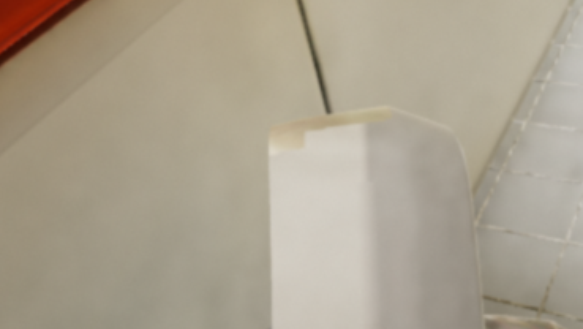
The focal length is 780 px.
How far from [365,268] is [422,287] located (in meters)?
0.012

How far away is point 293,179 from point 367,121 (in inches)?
0.90

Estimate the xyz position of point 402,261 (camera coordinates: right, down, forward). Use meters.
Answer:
(0.023, 0.020, 0.159)

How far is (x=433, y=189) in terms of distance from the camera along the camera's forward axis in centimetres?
16.8

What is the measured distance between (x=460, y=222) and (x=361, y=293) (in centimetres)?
2.7

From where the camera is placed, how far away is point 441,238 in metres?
0.163

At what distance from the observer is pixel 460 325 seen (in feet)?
0.517

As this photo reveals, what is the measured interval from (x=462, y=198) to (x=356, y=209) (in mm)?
24

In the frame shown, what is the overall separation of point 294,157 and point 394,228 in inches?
1.12

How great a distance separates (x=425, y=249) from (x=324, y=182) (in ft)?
0.086

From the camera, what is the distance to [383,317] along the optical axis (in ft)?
0.512

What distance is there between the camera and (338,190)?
168 millimetres

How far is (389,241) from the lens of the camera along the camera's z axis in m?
0.161

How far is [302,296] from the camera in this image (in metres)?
0.161

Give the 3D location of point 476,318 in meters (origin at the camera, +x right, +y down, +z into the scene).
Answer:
(0.038, 0.032, 0.159)

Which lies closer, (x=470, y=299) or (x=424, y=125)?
(x=470, y=299)

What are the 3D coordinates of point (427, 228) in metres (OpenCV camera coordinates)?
(0.029, 0.014, 0.163)

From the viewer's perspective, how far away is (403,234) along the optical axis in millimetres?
161

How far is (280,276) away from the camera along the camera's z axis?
163 mm
